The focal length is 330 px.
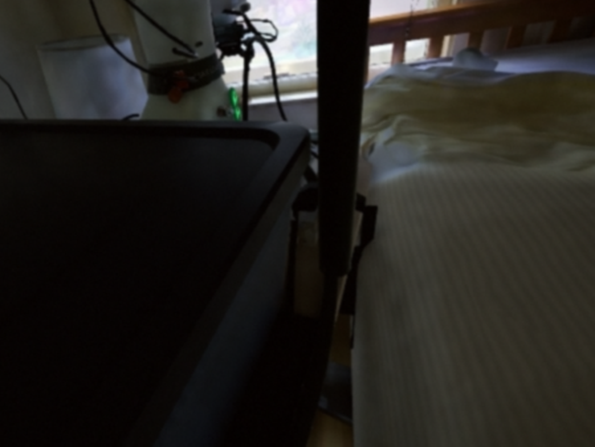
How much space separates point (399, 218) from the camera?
0.431m

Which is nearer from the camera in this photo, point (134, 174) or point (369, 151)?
point (134, 174)

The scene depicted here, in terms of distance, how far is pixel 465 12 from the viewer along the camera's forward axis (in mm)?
1035

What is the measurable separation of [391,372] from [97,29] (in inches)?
56.77

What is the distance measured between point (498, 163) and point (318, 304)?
13.55 inches

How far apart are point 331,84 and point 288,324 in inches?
8.52

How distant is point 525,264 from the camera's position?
1.161 feet

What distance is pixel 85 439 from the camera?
8.7 cm

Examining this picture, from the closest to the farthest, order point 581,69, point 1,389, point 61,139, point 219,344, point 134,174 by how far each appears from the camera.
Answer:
point 1,389
point 219,344
point 134,174
point 61,139
point 581,69

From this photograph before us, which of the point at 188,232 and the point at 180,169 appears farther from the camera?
the point at 180,169

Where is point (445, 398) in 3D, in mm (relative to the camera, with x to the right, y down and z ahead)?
(106, 132, 270)

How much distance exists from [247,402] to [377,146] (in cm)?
44.6

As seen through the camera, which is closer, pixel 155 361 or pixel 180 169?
pixel 155 361

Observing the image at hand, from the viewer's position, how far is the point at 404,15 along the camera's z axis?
41.03 inches

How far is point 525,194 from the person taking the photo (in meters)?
0.431

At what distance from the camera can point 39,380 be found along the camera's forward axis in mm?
108

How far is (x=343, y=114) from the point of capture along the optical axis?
0.868 ft

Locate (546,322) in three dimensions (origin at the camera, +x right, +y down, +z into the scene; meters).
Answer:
(0.193, 0.081, 0.308)

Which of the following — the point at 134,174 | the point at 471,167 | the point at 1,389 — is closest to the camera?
the point at 1,389

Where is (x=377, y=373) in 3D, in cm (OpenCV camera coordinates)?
(7.0, 14.3, 33.1)

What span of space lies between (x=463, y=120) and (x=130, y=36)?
115.8 cm

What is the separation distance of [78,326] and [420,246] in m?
0.340

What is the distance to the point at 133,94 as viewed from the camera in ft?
2.800
